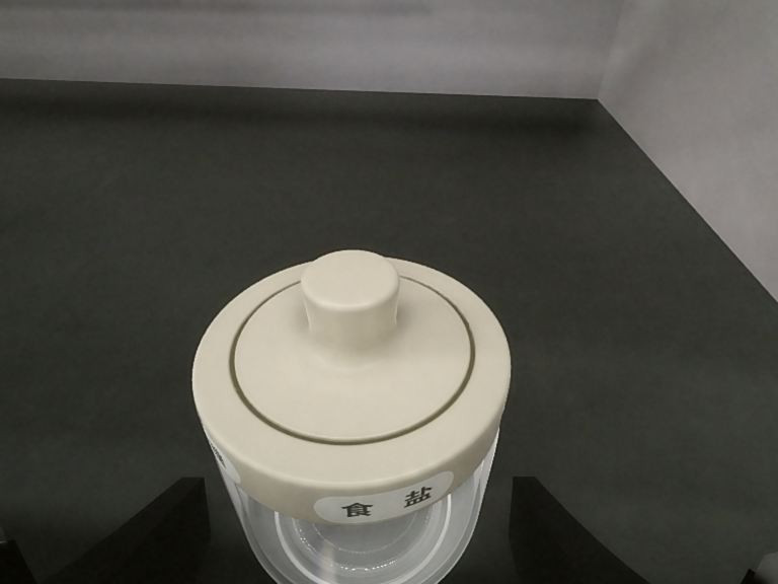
Looking at this frame, how far are the fingertips from the surface at column 600, row 280?
(A) 13.7 centimetres
(B) 32.0 centimetres
(C) 8.9 centimetres
(D) 20.9 centimetres
(D) 20.9 centimetres
Relative to the gripper, where exactly is the surface at column 217, row 301: left/right, above/below, ahead/behind?
(A) left by 8.8 centimetres / up by 1.9 centimetres / forward by 13.8 centimetres
(B) right by 8.8 centimetres / up by 1.9 centimetres / forward by 13.8 centimetres
(A) left by 8.8 centimetres / up by 1.9 centimetres / forward by 13.8 centimetres
Please report the left/right offset of the surface at column 127, row 512 from the gripper.
(A) left by 8.5 centimetres
(B) right by 8.5 centimetres
(A) left by 8.5 centimetres
In the wrist-mounted camera's frame, is an up or a down shift needed to point at the surface at column 127, row 512?
(A) down
(B) up
(A) down
Tell me whether the jaws would still fall short of the surface at column 127, row 512 once pushed 1 centimetre along their axis.
(A) Yes
(B) No
(A) Yes
